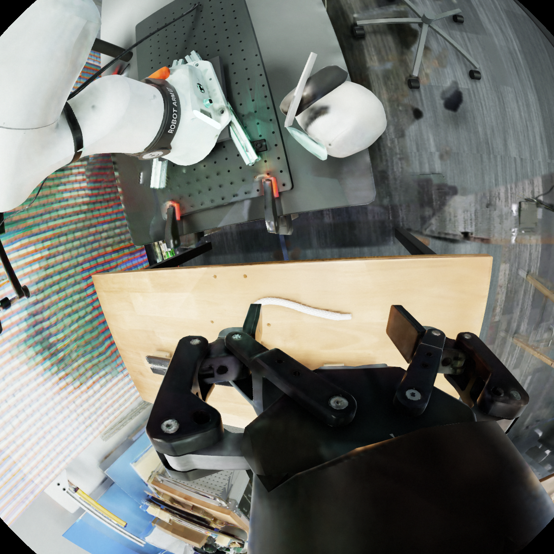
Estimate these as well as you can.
What distance is the white rope located at x=299, y=306 from the camera at in m?
Around 0.548 m
Give me the range from the camera to the rounded white headgear located at x=341, y=110. [m]
Around 0.251 m
Which one is more in the foreground, the spot at x=97, y=98 or the spot at x=198, y=327?
The spot at x=97, y=98
What distance separates the spot at x=198, y=327 from the rounded white headgear located at x=341, y=110 in m?
Around 0.617 m
